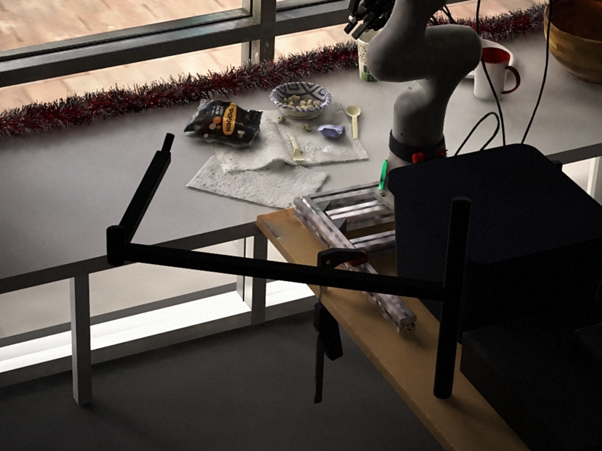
Q: Checking: how far is the red silver tinsel garland near [28, 121] from my camera right now?
A: ~4.46 m
Q: Need depth of the black snack bag near [225, 117] from the camera.
A: ~4.47 m
Q: the depth at the white paper towel near [280, 179]?
A: ~4.32 m
Q: I'd like to know how much farther the surface at [73, 103] is than the surface at [578, 301] from where the camera is.
A: ~0.72 m
Q: The black snack bag near [225, 117] is how far from the surface at [73, 103]?
A: ~0.36 m
Q: Quick check: how far is the white paper towel near [280, 179] from the red silver tinsel garland near [28, 121]?
A: ~0.63 m
Q: Depth reading at the surface at [245, 121]?
A: ~4.47 m
Q: Tell me which of the surface at [432, 261] and the surface at [311, 406] is more distant from the lens.
A: The surface at [311, 406]
